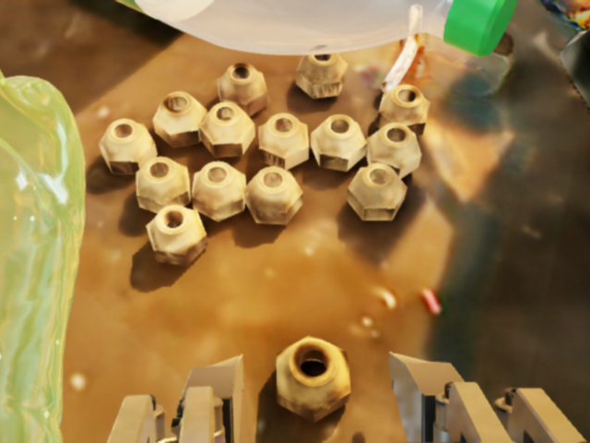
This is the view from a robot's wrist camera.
Prompt: The spot at x=336, y=389 — depth? A rough figure will do.
Response: 23 centimeters

Prompt: The small brass nut at x=390, y=149 — depth? A rough figure will do.
Response: 28 centimeters

Prompt: The spot at x=443, y=391 — depth? A rough figure will do.
Response: 17 centimeters

Prompt: The small whitish tube at x=416, y=40 — depth? A rough figure will do.
Response: 33 centimeters

Prompt: The spot at x=171, y=171 — depth? A rough figure will do.
Response: 27 centimeters

